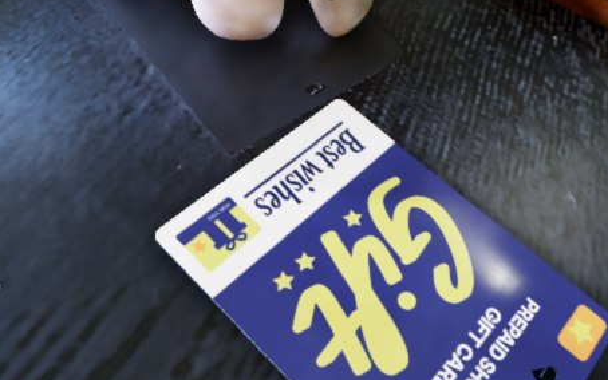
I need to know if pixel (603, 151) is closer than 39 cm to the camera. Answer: Yes.
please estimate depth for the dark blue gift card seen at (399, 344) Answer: 17.4 cm.
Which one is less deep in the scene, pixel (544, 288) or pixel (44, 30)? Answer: Pixel (544, 288).
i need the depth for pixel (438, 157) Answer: 21.6 cm.
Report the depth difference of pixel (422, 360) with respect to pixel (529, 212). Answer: -3.4 cm.
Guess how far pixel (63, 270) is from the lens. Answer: 18.4 cm.
